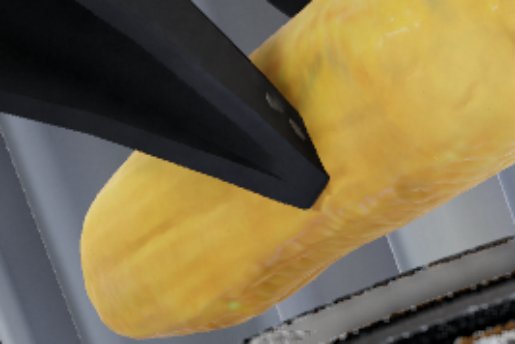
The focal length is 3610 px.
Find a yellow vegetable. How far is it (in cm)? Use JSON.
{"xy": [485, 12], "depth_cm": 56.4}
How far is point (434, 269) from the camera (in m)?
0.73
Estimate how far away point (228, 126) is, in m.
0.59
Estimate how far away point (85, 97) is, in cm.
59.9
